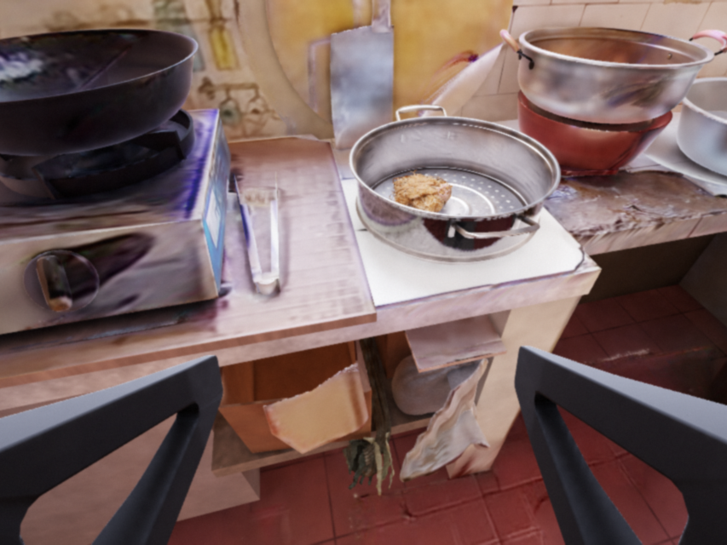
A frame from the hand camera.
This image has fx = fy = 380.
The camera is separated from the steel cleaver at column 362, row 84 by 27.7 inches.
The camera is separated from the golden-brown stringy block at column 405, row 192 by 23.5 inches.
The camera is separated from the steel perforated steamer at column 458, row 151 by 27.0 inches.
